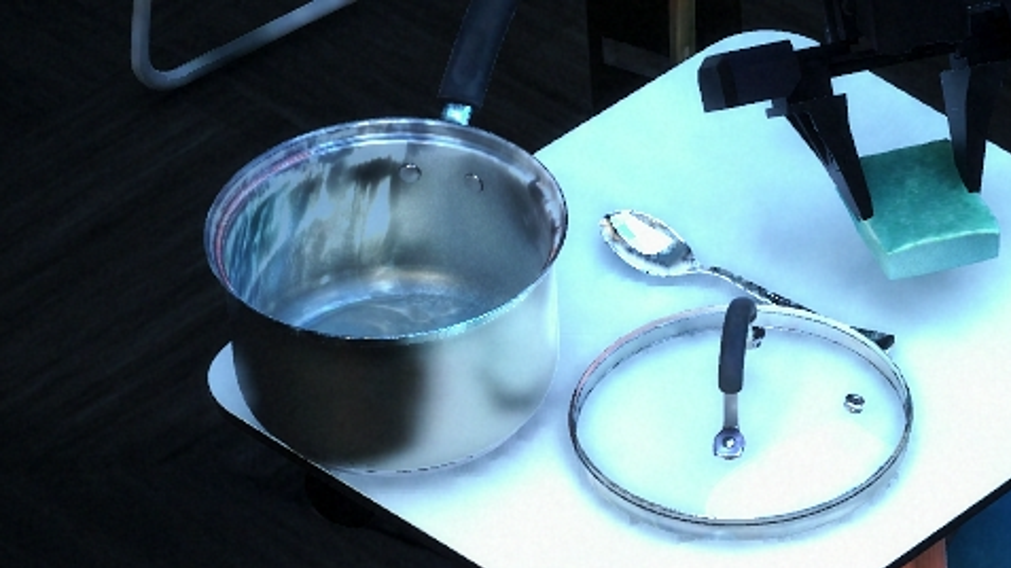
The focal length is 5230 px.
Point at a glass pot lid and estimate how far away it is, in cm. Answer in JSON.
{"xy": [677, 401], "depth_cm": 251.9}
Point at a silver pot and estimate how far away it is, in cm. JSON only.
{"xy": [371, 361], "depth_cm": 246.5}
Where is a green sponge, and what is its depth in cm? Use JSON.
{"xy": [939, 215], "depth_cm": 258.2}
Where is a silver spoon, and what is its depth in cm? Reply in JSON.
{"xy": [624, 227], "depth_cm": 265.4}
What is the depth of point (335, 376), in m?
2.475
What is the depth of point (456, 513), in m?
2.504
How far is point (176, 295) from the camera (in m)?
3.648
